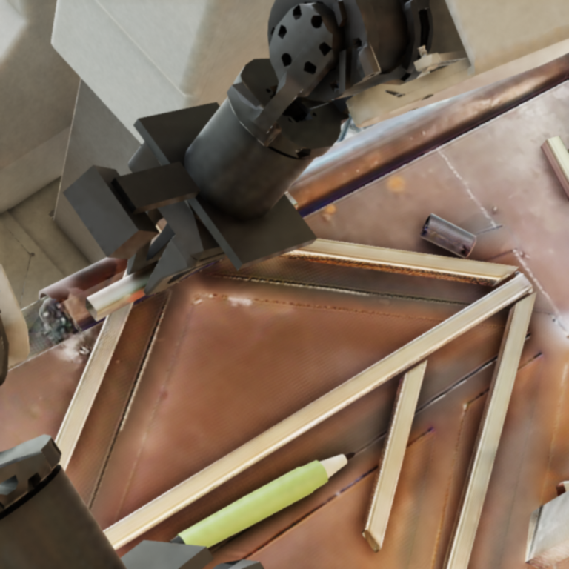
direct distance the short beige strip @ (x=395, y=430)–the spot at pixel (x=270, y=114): 25.5cm
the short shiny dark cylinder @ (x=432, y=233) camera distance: 89.9cm
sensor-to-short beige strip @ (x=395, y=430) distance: 83.5cm
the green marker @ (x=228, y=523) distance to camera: 78.1cm
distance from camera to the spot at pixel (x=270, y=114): 66.5cm
